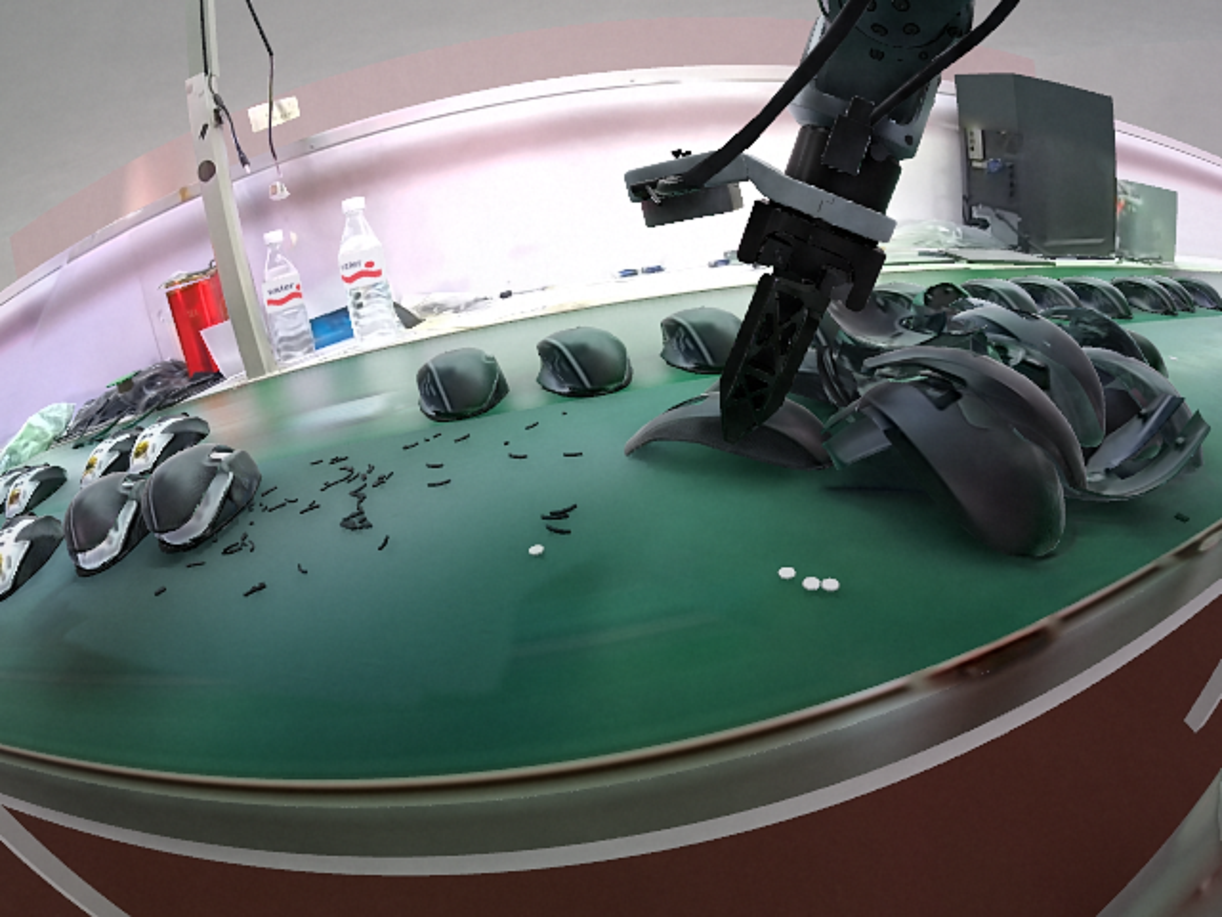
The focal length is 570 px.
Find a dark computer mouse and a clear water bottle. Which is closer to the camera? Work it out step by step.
Dark computer mouse: pixel (455, 384), depth: about 40.6 cm
Clear water bottle: pixel (377, 310), depth: about 74.2 cm
Compare the depths: 40.6 < 74.2
Closer to the camera: dark computer mouse
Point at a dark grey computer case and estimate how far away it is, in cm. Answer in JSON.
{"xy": [1072, 153], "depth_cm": 83.9}
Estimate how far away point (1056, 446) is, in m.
0.176
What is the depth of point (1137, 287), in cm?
48.3
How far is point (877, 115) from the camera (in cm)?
17.0
